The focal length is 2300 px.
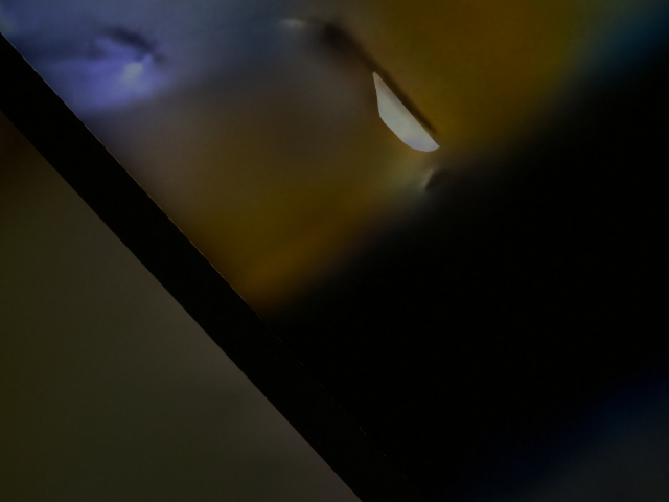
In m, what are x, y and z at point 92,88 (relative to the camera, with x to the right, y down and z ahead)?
(-0.401, -0.269, 3.814)

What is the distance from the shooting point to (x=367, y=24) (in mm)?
3765

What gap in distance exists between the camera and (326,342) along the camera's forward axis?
13.273ft

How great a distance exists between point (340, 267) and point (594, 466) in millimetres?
619

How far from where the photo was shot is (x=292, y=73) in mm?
3805

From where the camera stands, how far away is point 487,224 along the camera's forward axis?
155.07 inches

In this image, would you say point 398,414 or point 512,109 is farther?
point 398,414

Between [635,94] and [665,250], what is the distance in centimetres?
30.2

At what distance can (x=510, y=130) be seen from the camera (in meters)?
3.856

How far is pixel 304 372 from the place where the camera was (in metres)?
4.072

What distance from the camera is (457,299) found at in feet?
13.147

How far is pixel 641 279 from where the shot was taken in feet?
13.096

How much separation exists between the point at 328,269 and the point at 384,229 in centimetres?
12.2

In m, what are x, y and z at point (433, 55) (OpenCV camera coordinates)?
(0.163, -0.321, 3.792)

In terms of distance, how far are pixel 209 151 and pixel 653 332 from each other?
848 mm

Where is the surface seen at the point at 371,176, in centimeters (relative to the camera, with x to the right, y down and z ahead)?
(6.3, -12.6, 389.4)

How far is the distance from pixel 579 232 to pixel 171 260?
2.304 ft

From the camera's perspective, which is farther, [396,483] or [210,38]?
[396,483]

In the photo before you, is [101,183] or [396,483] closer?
[101,183]

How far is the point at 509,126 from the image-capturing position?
12.640 feet

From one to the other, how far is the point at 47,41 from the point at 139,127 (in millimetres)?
212
